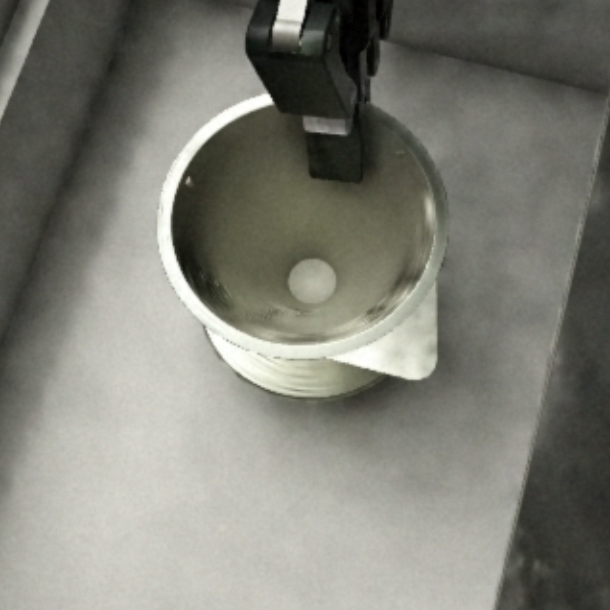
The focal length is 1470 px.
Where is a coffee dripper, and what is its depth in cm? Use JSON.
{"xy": [258, 238], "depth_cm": 60.2}
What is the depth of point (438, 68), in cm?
72.8
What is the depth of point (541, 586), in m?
0.471
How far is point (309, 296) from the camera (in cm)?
62.1
